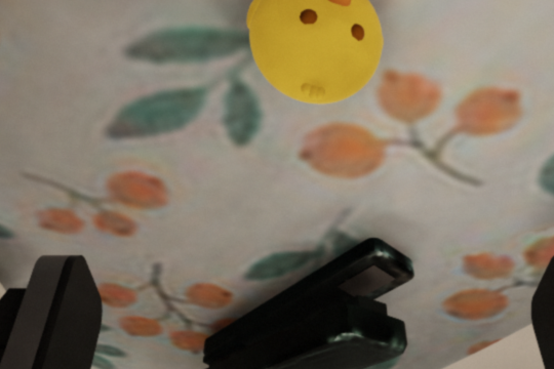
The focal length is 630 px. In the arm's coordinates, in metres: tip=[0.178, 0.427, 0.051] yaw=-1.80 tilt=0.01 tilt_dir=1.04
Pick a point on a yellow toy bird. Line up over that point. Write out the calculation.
Yellow toy bird: pixel (308, 52)
Where the gripper would land: (314, 91)
Gap right in the image: about -0.002 m
Gap up in the image: about 0.008 m
Image right, in the arm's axes = (cos(yaw), sin(yaw)) = (cos(-1.80), sin(-1.80)) = (-0.227, -0.974)
Image up, in the arm's axes = (-sin(yaw), cos(yaw)) = (0.974, -0.227)
Move = gap right * image right + gap up * image up = -0.002 * (-0.227, -0.974) + 0.008 * (0.974, -0.227) = (0.008, 0.000) m
New position = tip + move = (0.178, 0.427) + (0.008, 0.000) = (0.186, 0.427) m
Distance to move = sqrt(0.008^2 + 0.000^2) = 0.008 m
Lined up already (within 0.02 m)? 0.008 < 0.02, so yes
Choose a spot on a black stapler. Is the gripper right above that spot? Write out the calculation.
Black stapler: pixel (252, 356)
Where the gripper would land: (314, 91)
Gap right in the image: about -0.024 m
Gap up in the image: about -0.161 m
Image right, in the arm's axes = (cos(yaw), sin(yaw)) = (cos(-1.80), sin(-1.80)) = (-0.227, -0.974)
Image up, in the arm's axes = (-sin(yaw), cos(yaw)) = (0.974, -0.227)
Move = gap right * image right + gap up * image up = -0.024 * (-0.227, -0.974) + (-0.161) * (0.974, -0.227) = (-0.151, 0.060) m
New position = tip + move = (0.178, 0.427) + (-0.151, 0.060) = (0.027, 0.487) m
Distance to move = sqrt((-0.151)^2 + 0.060^2) = 0.162 m
Lined up (within 0.02 m)? 0.162 >= 0.02, so no
